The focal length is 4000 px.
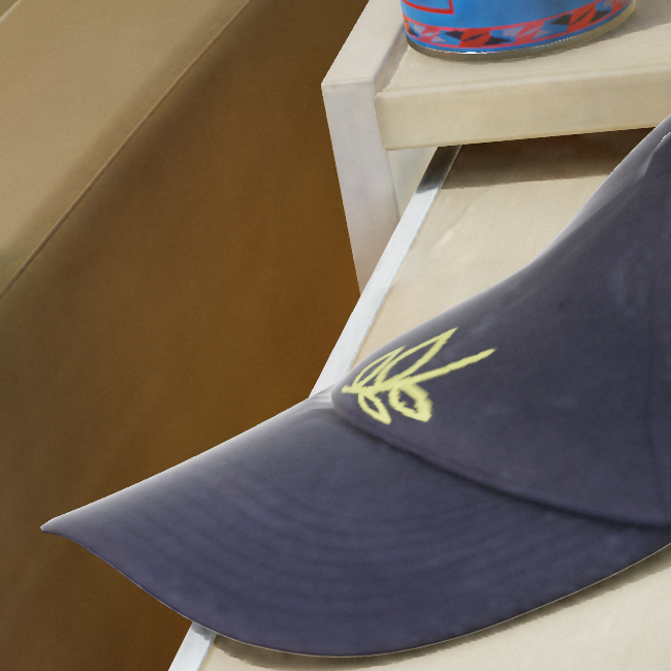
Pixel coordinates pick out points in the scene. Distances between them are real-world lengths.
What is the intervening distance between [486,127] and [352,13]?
1.246ft

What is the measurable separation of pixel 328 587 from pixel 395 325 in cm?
20.1

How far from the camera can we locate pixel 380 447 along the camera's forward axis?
102.4cm

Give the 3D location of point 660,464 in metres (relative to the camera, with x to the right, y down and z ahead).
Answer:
(0.081, 0.032, 0.998)

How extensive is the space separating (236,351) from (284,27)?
144 mm

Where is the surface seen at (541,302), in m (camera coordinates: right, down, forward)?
(0.054, -0.008, 1.041)

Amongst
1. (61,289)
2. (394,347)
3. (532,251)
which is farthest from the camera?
(61,289)

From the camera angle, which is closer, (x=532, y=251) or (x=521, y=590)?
(x=521, y=590)

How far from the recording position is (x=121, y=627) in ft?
4.36

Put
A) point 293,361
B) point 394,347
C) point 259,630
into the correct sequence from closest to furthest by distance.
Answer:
1. point 259,630
2. point 394,347
3. point 293,361

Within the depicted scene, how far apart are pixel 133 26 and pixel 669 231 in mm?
481

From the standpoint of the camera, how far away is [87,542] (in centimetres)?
100.7

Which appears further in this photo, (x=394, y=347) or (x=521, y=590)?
(x=394, y=347)

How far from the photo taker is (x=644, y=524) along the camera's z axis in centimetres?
99.3

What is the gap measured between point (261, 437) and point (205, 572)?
0.250ft

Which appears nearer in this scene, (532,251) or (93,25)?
(532,251)

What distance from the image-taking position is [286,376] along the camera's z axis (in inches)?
59.55

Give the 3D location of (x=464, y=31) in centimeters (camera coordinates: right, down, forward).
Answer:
(4.0, -9.5, 125.5)

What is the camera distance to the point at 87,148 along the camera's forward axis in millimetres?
1362

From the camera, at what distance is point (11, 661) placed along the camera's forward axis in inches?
48.71

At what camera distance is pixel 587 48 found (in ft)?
4.12

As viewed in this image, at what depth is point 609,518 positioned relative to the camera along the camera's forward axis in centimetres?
99.4

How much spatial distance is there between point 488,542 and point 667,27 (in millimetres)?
317
